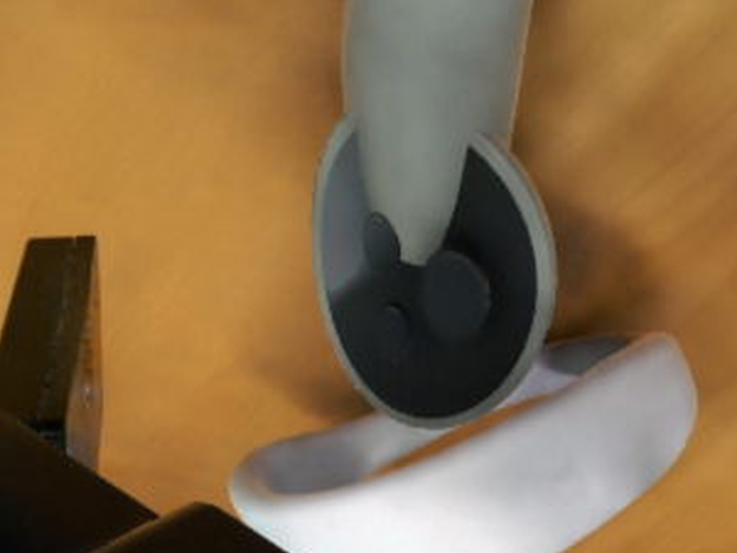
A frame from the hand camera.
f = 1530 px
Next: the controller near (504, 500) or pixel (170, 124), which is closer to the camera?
The controller near (504, 500).
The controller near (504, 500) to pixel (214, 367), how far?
123 millimeters.
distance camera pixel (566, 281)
351 millimeters.
